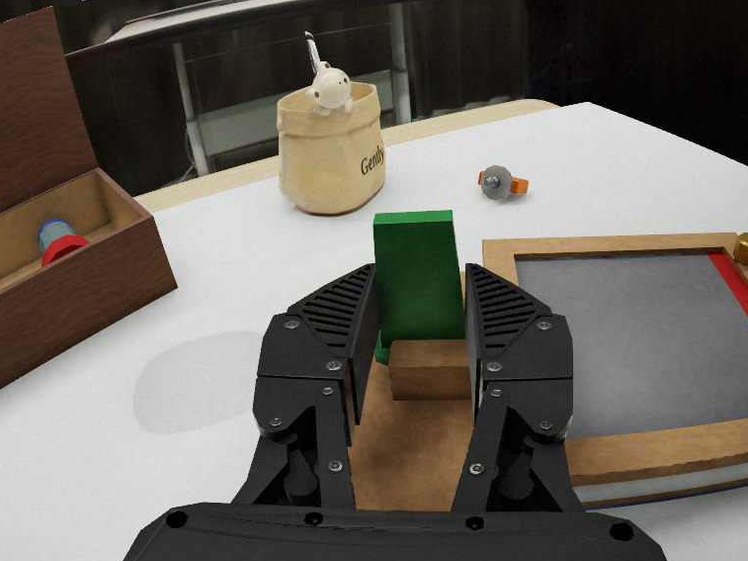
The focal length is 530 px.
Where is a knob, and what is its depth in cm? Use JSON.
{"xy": [499, 178], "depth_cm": 36.0}
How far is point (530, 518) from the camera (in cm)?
7.1
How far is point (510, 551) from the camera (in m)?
0.065
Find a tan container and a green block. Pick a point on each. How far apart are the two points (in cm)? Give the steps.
Tan container: at (349, 172), depth: about 34.4 cm
Green block: at (427, 252), depth: about 18.9 cm
Offset across the image: about 7.3 cm
Depth offset = 34.4 - 18.9 = 15.5 cm
Distance = sqrt(offset across the image^2 + depth offset^2) = sqrt(7.3^2 + 15.5^2) = 17.1 cm
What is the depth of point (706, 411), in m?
0.170
